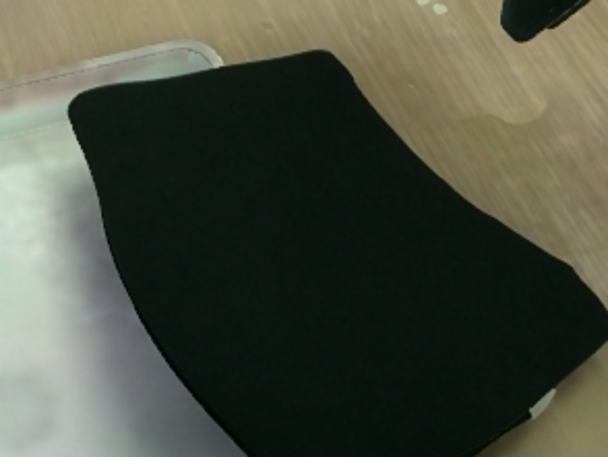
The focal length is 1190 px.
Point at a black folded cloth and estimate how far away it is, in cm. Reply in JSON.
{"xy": [274, 257], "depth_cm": 48.5}
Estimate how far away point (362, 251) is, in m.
0.497
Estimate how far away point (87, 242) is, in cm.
53.5
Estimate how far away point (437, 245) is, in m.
0.507
